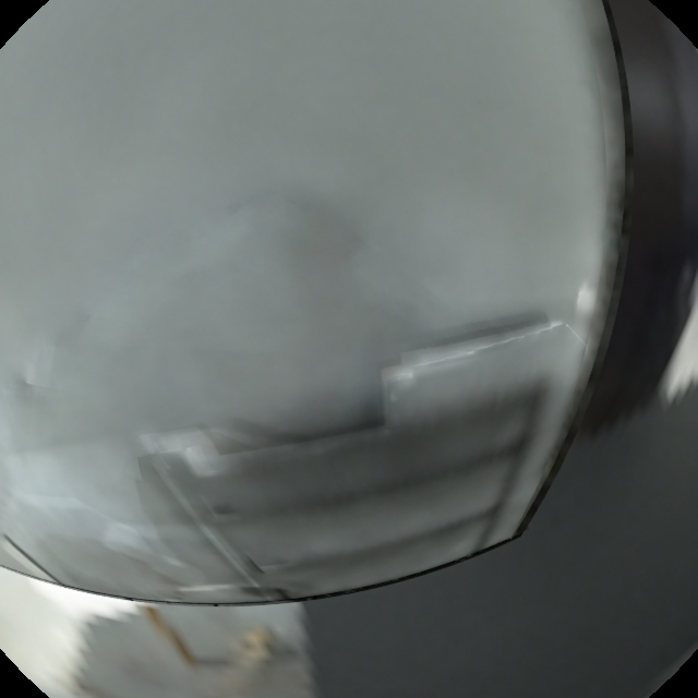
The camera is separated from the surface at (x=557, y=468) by 91 cm.
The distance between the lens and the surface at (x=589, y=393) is 75 cm.
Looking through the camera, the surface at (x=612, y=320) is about 63 cm away.
